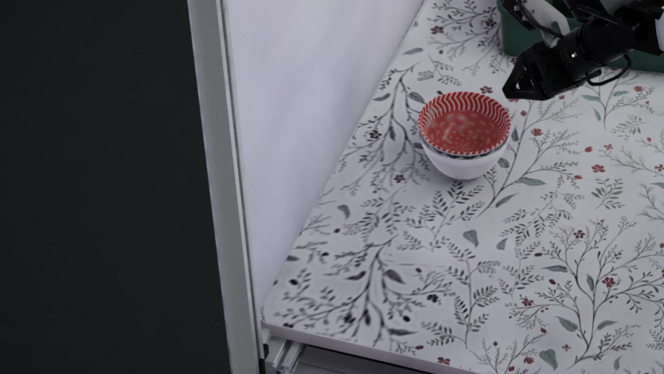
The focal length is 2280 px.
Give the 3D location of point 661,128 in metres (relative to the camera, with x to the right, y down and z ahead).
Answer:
(0.436, -0.077, 3.020)

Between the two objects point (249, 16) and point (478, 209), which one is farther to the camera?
point (478, 209)

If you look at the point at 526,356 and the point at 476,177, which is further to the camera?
the point at 476,177

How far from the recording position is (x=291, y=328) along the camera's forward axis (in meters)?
2.76

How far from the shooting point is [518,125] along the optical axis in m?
3.03

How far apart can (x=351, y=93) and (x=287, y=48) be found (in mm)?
303

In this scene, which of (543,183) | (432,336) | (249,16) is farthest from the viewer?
(543,183)

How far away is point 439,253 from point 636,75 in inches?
17.54

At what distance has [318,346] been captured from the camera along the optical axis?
2.85 metres

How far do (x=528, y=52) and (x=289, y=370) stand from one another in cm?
48.5

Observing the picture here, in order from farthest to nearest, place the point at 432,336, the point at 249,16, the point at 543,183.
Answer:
1. the point at 543,183
2. the point at 432,336
3. the point at 249,16

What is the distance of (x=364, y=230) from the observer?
288.6 centimetres

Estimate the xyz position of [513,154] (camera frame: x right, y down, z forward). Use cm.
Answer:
(23.8, -4.2, 298.8)

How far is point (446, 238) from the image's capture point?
2.87 meters

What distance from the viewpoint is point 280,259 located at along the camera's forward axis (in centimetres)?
283.1

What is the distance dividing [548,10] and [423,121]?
0.750 feet

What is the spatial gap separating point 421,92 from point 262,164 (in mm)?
454

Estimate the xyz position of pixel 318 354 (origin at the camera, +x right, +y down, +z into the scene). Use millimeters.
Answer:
(-17, 204, 2783)

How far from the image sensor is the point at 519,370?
269.7cm

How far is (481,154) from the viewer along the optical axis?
288.7cm

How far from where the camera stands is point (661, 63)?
308.7 centimetres

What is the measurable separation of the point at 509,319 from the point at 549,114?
1.281 ft
